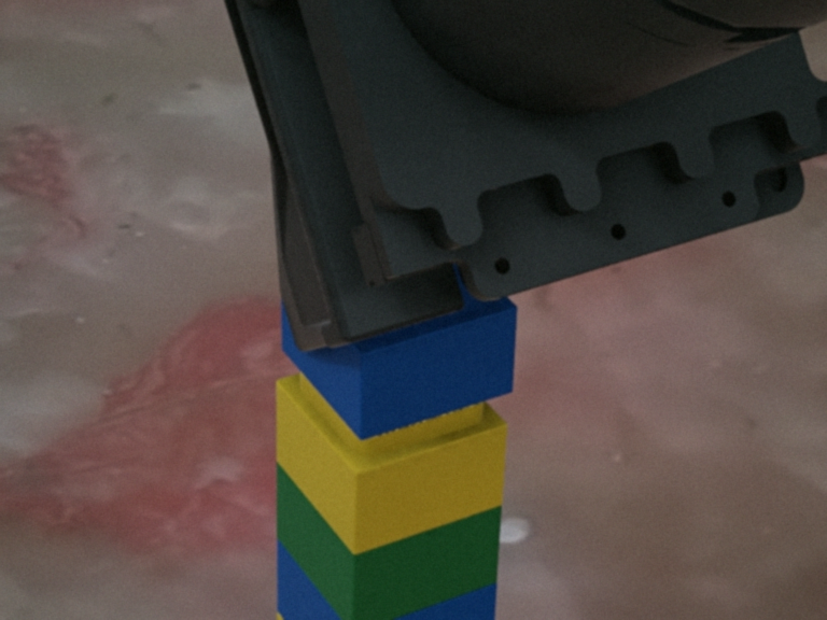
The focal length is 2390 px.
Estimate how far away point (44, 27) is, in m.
0.76
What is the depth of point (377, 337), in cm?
41.8
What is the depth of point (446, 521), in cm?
44.3
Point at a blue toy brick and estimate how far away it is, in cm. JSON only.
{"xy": [297, 591], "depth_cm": 46.6}
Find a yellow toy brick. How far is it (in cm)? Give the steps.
Location: (398, 499)
Edge pixels: (276, 454), (502, 491)
Size in pixels = √((502 − 276)² + (491 − 454)²) = 229 px
Physical size ≈ 4.4 cm
Distance = focal length × physical size ÷ size in pixels = 2390 × 4.4 ÷ 229 = 45.9 cm
